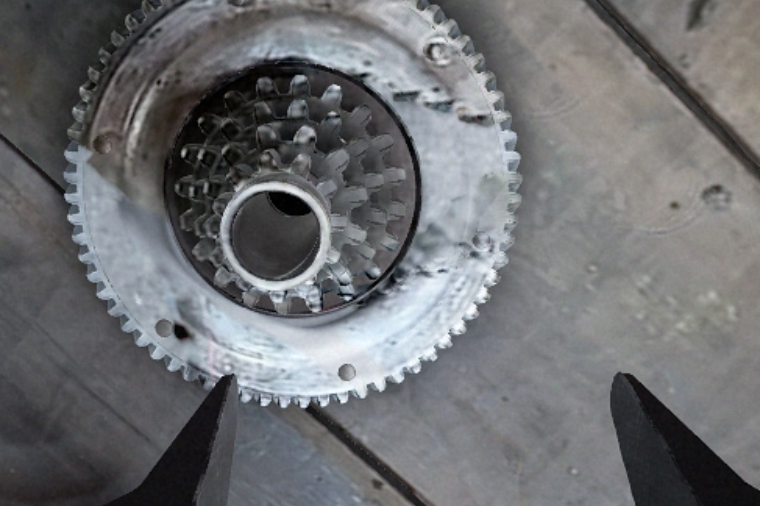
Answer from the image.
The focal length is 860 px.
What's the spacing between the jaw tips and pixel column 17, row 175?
Around 6.3 inches.

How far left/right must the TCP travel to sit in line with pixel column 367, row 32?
0.3 inches to the left.

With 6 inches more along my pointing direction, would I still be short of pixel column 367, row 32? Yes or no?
No.

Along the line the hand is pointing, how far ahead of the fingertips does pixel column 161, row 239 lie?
Around 3.8 inches.

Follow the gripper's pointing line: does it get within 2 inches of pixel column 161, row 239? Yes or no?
No.

